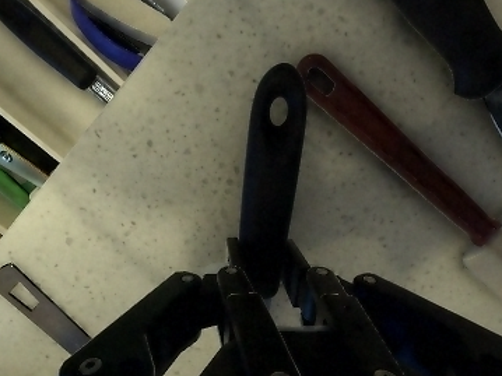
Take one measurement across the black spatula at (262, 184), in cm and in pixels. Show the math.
Actual size ≈ 2.6 cm
Endpoints: (243, 182), (296, 189)
Size in the image = √((296 − 243)² + (189 − 182)²) = 53 px
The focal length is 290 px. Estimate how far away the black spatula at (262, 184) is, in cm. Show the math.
Distance = focal length × actual size ÷ size in the image = 290 × 2.6 ÷ 53 = 14.2 cm
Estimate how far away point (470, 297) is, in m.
0.211
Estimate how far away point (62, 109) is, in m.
0.302
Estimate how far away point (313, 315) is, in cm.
12.6
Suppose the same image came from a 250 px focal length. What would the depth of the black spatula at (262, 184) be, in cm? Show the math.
Distance = focal length × actual size ÷ size in the image = 250 × 2.6 ÷ 53 = 12.3 cm
